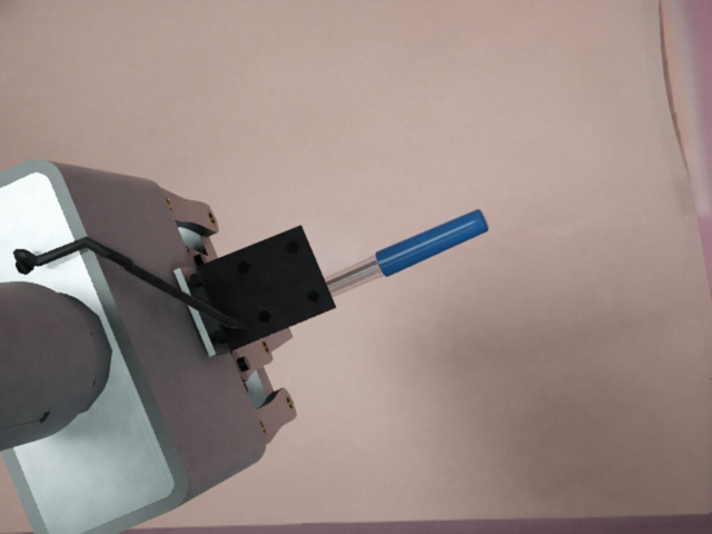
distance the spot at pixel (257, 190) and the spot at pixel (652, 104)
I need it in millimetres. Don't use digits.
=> one hundred seventy-seven millimetres
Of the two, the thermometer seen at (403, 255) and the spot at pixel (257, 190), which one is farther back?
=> the spot at pixel (257, 190)
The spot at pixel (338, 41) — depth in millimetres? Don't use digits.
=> eight hundred seventy-one millimetres
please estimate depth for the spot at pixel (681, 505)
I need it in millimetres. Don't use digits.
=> eight hundred thirty millimetres
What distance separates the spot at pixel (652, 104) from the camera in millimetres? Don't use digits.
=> eight hundred sixty millimetres
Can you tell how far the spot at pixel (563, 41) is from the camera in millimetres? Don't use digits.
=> eight hundred sixty-nine millimetres
